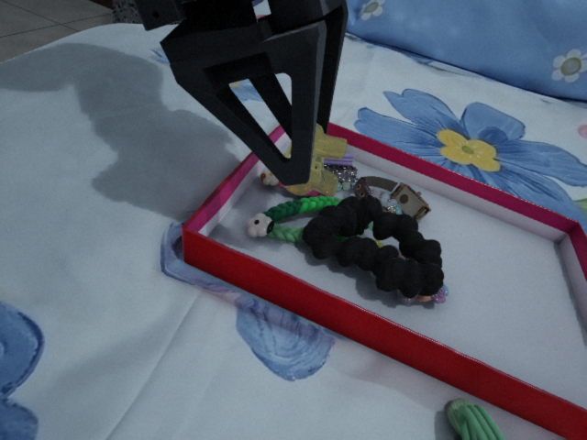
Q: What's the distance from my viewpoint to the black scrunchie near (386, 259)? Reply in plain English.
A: Estimated at 25.3 centimeters.
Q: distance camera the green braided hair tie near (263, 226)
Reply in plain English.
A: Around 27.4 centimeters.
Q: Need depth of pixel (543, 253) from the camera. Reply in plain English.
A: Pixel (543, 253) sits about 36.0 centimeters away.
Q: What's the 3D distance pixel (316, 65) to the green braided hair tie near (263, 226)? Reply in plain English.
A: About 13.8 centimeters apart.
